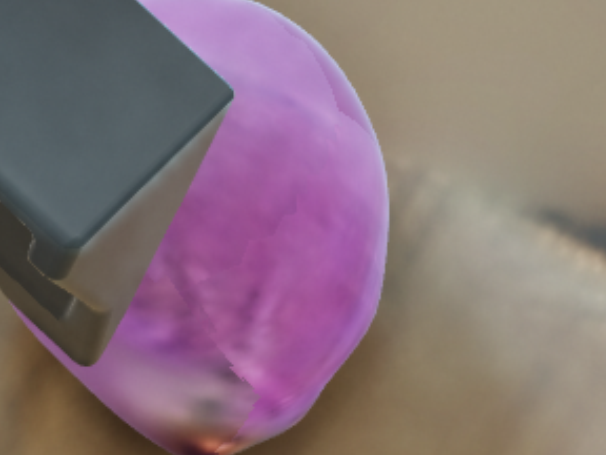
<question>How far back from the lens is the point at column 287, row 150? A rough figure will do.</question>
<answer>35 cm</answer>
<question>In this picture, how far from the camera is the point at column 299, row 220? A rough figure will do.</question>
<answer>35 cm</answer>
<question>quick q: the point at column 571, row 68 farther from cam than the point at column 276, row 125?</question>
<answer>Yep</answer>
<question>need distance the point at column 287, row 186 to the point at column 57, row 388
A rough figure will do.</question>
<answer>5 cm</answer>
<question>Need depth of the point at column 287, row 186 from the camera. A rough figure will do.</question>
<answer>35 cm</answer>
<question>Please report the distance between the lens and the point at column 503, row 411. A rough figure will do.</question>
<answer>39 cm</answer>
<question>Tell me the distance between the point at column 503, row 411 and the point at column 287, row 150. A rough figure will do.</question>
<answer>5 cm</answer>
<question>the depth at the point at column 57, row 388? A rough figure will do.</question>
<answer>39 cm</answer>
